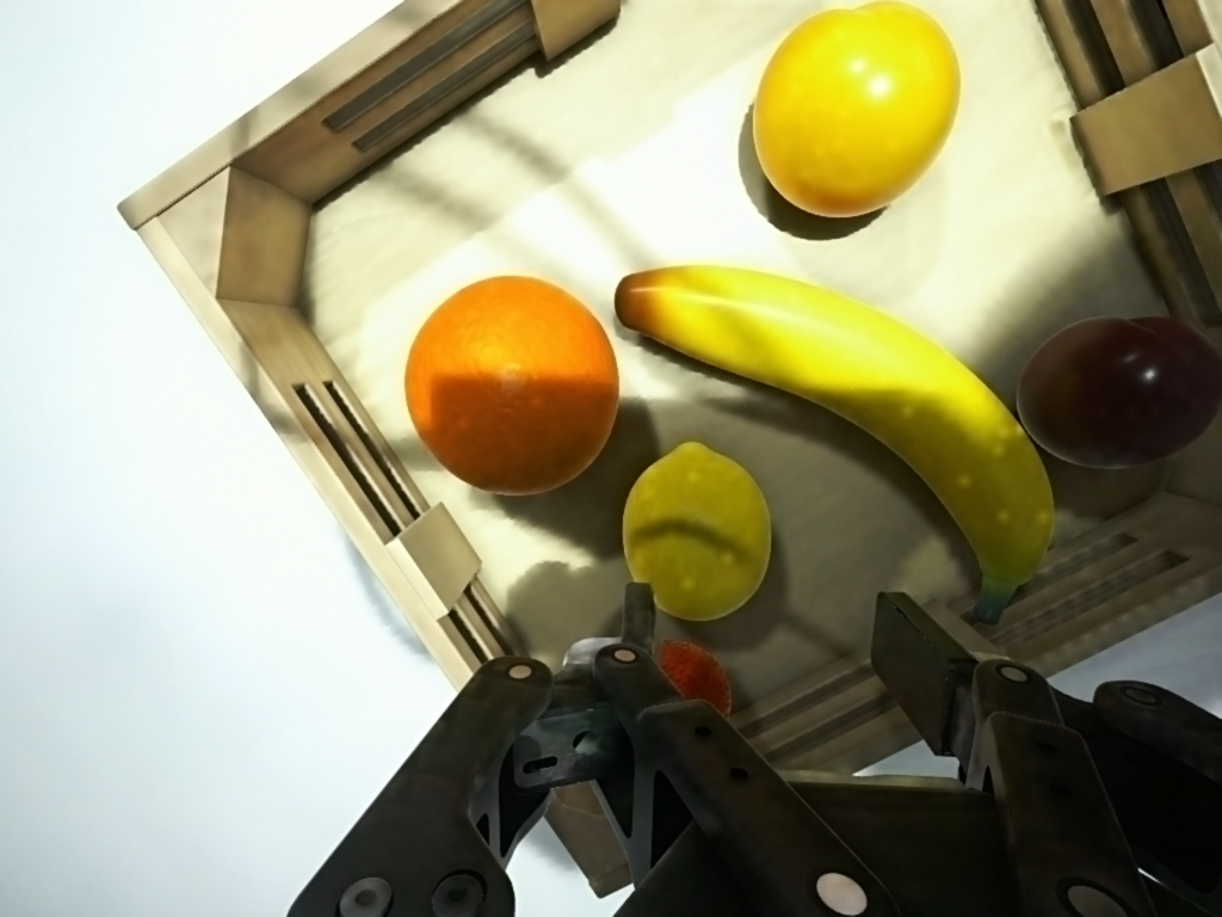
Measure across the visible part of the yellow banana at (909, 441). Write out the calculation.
Real size ≈ 15.3 cm
Edge pixels: (697, 265), (1045, 554)
Size in pixels = √((1045 - 697)² + (554 - 265)²) = 452 px
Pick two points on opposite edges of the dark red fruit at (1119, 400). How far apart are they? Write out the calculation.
Real size ≈ 4.9 cm
Edge pixels: (1119, 317), (1119, 467)
Size in pixels = 467 - 317 = 150 px
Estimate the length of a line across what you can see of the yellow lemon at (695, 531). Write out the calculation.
Real size ≈ 5.5 cm
Edge pixels: (642, 472), (752, 594)
Size in pixels = √((752 - 642)² + (594 - 472)²) = 164 px
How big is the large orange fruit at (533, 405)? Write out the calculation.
Real size ≈ 6.7 cm
Edge pixels: (436, 308), (591, 463)
Size in pixels = √((591 - 436)² + (463 - 308)²) = 219 px
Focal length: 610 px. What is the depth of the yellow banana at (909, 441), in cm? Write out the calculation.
Distance = focal length × real size / size in pixels = 610 × 15.3 / 452 = 20.6 cm
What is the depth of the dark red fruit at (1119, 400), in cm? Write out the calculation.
Distance = focal length × real size / size in pixels = 610 × 4.9 / 150 = 19.9 cm
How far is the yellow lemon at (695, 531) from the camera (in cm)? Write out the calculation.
Distance = focal length × real size / size in pixels = 610 × 5.5 / 164 = 20.5 cm
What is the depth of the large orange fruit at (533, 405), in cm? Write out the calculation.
Distance = focal length × real size / size in pixels = 610 × 6.7 / 219 = 18.7 cm
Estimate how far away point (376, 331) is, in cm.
23.5
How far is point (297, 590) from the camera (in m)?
0.260
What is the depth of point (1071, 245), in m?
0.224
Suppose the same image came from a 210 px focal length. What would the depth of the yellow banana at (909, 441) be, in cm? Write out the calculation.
Distance = focal length × real size / size in pixels = 210 × 15.3 / 452 = 7.1 cm
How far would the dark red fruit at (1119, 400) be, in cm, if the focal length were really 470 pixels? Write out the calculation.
Distance = focal length × real size / size in pixels = 470 × 4.9 / 150 = 15.4 cm
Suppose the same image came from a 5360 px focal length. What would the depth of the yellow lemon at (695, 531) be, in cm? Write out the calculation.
Distance = focal length × real size / size in pixels = 5360 × 5.5 / 164 = 179.8 cm
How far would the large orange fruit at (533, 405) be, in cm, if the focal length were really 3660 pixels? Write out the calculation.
Distance = focal length × real size / size in pixels = 3660 × 6.7 / 219 = 112.0 cm
